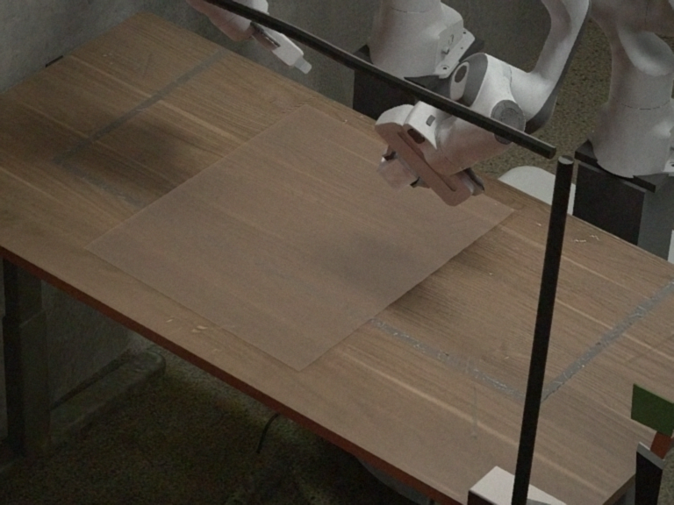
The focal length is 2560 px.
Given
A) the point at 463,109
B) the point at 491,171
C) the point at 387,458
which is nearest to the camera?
the point at 463,109

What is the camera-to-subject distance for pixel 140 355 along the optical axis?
5.454 meters

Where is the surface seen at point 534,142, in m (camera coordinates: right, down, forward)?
(0.258, -0.144, 3.342)

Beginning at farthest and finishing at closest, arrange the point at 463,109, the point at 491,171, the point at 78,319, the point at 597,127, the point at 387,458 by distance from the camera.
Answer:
the point at 491,171
the point at 78,319
the point at 597,127
the point at 387,458
the point at 463,109

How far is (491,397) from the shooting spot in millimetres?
4136

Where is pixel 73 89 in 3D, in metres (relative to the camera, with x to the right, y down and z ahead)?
(-0.492, -0.304, 4.781)

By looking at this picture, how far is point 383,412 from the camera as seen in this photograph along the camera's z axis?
4.097m

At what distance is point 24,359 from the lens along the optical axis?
5.036 m

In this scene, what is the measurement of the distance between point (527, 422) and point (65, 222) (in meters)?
1.185

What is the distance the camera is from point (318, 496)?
16.999 feet

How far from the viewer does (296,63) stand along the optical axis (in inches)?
170.44

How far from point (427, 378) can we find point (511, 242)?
402mm

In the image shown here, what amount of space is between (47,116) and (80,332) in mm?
760

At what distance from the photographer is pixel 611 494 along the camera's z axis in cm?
396.5

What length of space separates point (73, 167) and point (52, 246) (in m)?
0.235

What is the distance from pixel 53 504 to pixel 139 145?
87.6cm

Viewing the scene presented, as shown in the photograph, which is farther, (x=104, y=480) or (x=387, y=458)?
(x=104, y=480)

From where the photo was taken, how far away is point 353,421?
4.077 m

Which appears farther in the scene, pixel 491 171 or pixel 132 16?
pixel 491 171

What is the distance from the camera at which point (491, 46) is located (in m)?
6.283

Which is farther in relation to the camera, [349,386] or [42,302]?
[42,302]

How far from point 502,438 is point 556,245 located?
2.396ft

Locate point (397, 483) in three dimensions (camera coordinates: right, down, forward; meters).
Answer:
(0.122, 0.461, 5.103)
